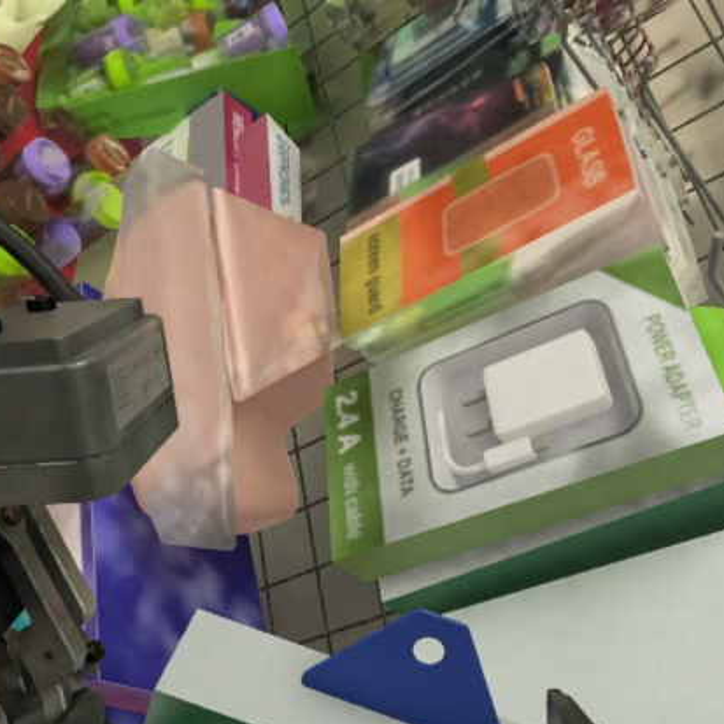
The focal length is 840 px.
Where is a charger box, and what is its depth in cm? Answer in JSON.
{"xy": [447, 419], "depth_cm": 34.2}
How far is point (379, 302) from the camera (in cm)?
45.1
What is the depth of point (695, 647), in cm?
29.8
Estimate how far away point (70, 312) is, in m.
0.151
